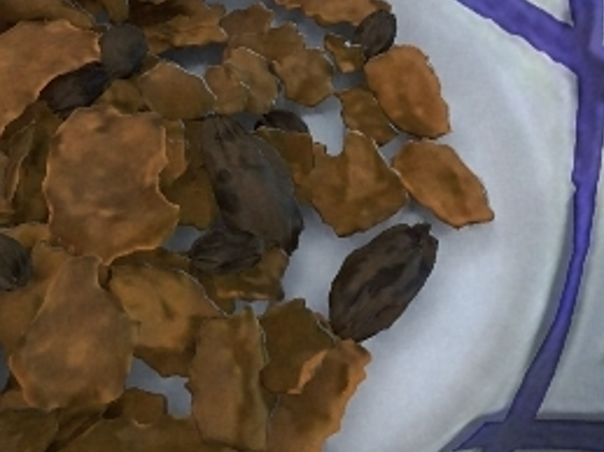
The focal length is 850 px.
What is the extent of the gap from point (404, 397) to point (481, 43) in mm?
61

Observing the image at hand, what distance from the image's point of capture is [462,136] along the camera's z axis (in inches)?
5.58

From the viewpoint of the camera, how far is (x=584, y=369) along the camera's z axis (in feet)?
0.328

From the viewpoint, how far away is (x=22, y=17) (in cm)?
13.3

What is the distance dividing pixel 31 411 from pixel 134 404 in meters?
0.015

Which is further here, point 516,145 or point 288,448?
point 516,145

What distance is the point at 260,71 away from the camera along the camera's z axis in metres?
0.138

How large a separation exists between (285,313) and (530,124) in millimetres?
52

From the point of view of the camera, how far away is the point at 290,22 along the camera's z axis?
148 millimetres

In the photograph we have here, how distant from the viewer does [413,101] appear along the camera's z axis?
0.138 metres

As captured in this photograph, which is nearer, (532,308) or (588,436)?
(588,436)

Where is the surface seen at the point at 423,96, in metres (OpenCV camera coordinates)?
(0.019, -0.021, 0.138)

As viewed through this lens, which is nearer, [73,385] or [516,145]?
[73,385]

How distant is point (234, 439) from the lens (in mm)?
106

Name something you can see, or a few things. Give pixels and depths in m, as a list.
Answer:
- raisin [246, 189]: 0.119 m

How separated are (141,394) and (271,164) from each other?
37 mm

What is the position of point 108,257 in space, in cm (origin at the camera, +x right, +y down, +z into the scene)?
(-2.5, 0.4, 11.0)

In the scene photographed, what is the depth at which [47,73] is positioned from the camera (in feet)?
0.407
